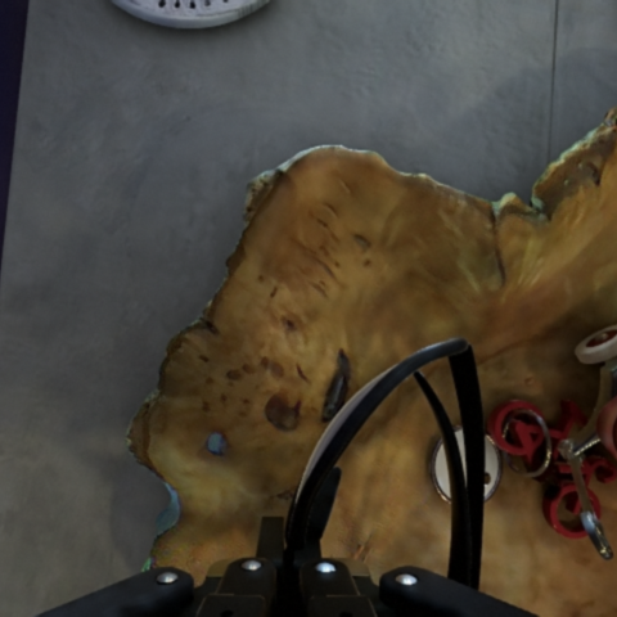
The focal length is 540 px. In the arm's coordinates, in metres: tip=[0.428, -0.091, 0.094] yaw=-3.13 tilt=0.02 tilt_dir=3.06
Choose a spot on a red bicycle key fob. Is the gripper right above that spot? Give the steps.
Red bicycle key fob: pixel (525, 447)
Going straight down, the gripper lands at: (288, 529)
Error right in the picture ~ 0.089 m
Error up in the picture ~ 0.025 m
Picture right, in the arm's axes = (cos(yaw), sin(yaw)) = (cos(-3.13), sin(-3.13)) = (-1.000, -0.012)
Picture up, in the arm's axes = (-sin(yaw), cos(yaw)) = (0.012, -1.000)
Move = error right * picture right + error up * picture up = 0.089 * (-1.000, -0.012) + 0.025 * (0.012, -1.000) = (-0.089, -0.026) m
Goal = tip + move = (0.428, -0.091) + (-0.089, -0.026) = (0.339, -0.117) m
Length of the move = sqrt((-0.089)**2 + (-0.026)**2) = 0.093 m
Lined up (within 0.02 m)? 0.093 >= 0.02, so no
